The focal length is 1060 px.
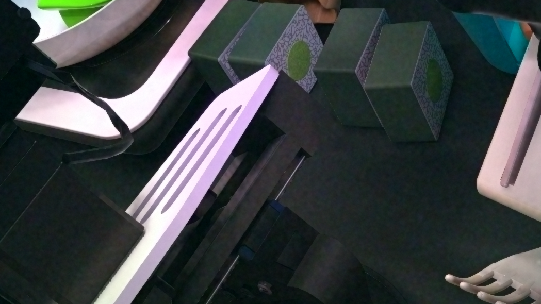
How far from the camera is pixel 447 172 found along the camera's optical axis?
0.427 metres

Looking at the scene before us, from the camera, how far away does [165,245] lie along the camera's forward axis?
26.3 cm

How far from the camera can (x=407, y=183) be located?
0.432m

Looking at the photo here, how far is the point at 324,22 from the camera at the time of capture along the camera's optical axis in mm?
516

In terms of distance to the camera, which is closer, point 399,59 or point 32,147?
point 32,147

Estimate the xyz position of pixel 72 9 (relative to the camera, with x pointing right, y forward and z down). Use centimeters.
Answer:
(-9.5, 51.3, -6.9)

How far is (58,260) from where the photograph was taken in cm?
27.0

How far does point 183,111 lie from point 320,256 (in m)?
0.227

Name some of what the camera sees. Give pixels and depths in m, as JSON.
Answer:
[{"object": "toy fork", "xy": [526, 278], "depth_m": 0.296}]

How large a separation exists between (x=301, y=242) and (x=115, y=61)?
0.242 metres

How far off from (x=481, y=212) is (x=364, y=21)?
98 mm

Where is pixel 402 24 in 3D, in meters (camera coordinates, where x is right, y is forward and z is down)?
(0.055, 0.439, -0.053)

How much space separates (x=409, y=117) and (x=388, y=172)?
0.084 ft

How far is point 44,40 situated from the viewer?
1.602ft

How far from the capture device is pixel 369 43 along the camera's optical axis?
44.0 centimetres

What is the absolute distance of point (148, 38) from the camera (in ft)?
1.677

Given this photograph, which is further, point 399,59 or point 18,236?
point 399,59

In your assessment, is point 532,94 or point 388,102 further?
point 388,102
